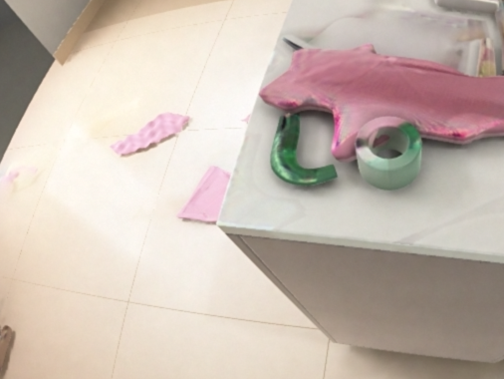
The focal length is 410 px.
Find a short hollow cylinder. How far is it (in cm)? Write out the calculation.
Pixel: (392, 172)
Edges: (387, 116), (387, 190)
Span in the image = 190 - 116 = 74 px
True span ≈ 5.7 cm
Depth = focal length × true span / span in the image = 410 × 5.7 / 74 = 31.6 cm
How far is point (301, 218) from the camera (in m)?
0.323
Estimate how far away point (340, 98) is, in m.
0.332
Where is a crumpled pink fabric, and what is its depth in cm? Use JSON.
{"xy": [372, 86], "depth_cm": 33.0}
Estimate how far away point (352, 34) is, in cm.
39.3
